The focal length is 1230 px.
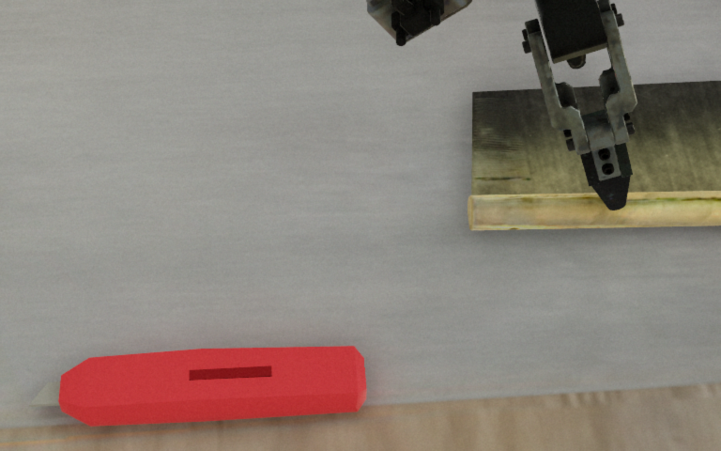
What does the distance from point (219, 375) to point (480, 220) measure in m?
0.151

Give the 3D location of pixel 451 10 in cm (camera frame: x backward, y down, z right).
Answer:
(-52.7, -9.2, 3.9)

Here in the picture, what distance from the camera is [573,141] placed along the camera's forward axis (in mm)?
519

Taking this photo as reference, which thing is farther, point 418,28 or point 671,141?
point 671,141

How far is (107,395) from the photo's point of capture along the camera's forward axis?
51.4cm

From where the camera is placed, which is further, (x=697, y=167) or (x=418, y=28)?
(x=697, y=167)

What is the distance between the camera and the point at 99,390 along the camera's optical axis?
1.692 feet

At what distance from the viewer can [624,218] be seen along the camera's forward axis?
0.592 m

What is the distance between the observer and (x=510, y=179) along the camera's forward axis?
1.999 feet

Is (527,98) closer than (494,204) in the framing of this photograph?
No

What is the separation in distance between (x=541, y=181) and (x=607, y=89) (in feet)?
0.304

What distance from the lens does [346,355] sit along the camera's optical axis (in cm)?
53.0

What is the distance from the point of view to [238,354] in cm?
52.8

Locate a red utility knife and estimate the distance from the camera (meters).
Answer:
(111,389), 0.516 meters

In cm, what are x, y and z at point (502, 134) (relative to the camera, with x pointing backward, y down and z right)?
(-62.9, -4.6, 7.3)

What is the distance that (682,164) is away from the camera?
2.023ft

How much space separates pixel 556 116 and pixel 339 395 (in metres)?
0.149

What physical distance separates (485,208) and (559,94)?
81 millimetres
